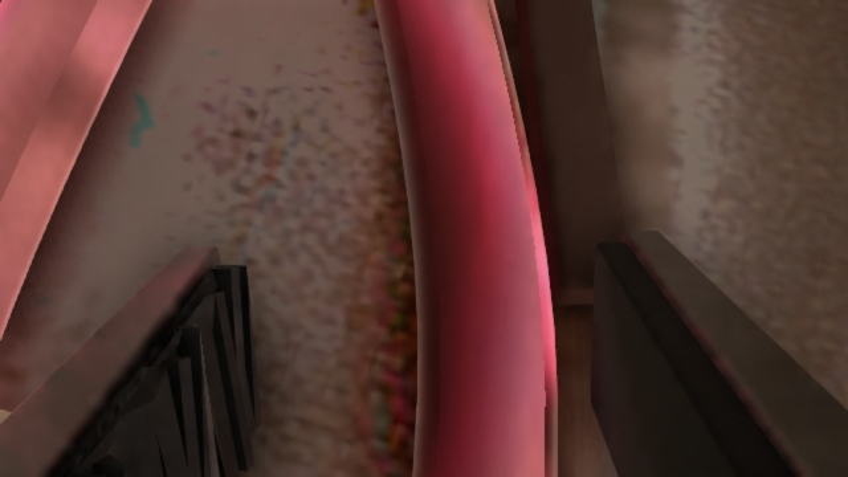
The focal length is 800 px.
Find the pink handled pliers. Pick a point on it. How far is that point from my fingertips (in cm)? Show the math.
Where the fingertips would meet: pixel (422, 330), depth ≈ 8.6 cm
Pink handled pliers: pixel (504, 422), depth ≈ 8.2 cm
Forward = object depth - fingertip depth = 8.2 - 8.6 = -0.4 cm
Right of the fingertips ≈ 0.8 cm
Down from the fingertips ≈ 0.9 cm
Total distance = sqrt(forward^2 + right^2 + down^2) = sqrt((-0.4)^2 + 0.8^2 + 0.9^2) = 1.3 cm
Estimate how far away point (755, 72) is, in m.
0.116
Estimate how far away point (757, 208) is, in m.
0.109
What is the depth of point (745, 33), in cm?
11.8
